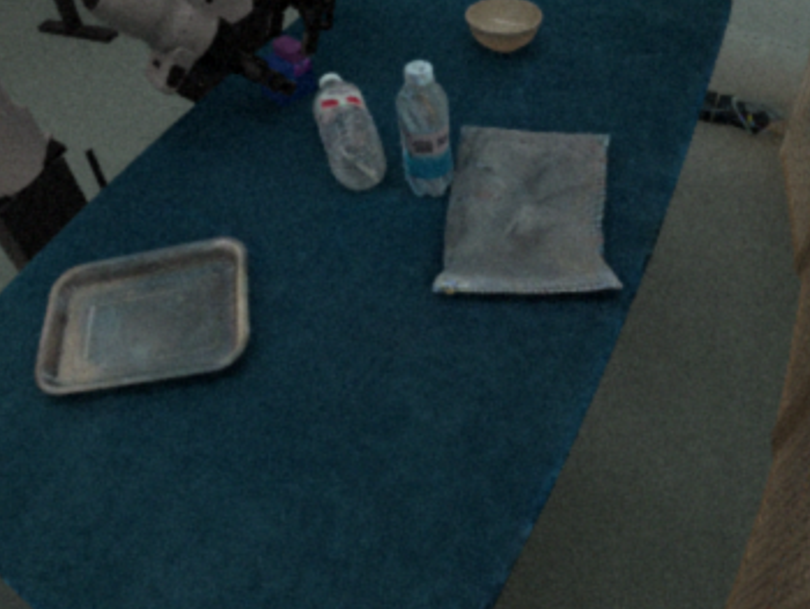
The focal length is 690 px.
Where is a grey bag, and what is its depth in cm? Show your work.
Location: (501, 197)
Endpoints: (449, 209), (603, 207)
Apparent size = √((603 - 449)² + (209 - 207)²) = 154 px
Physical size ≈ 17.9 cm
Distance from the camera = focal length × physical size / apparent size = 690 × 17.9 / 154 = 80.2 cm
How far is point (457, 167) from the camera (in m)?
0.834
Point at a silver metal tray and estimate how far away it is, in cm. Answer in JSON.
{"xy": [102, 311], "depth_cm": 74.8}
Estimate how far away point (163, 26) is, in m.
0.769
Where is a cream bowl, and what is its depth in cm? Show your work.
Location: (501, 15)
Endpoints: (468, 24), (538, 24)
Apparent size = 538 - 468 = 70 px
Physical size ≈ 11.2 cm
Distance from the camera = focal length × physical size / apparent size = 690 × 11.2 / 70 = 110.4 cm
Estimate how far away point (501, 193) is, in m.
0.781
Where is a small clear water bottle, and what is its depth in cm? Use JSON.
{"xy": [436, 167], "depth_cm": 78.7}
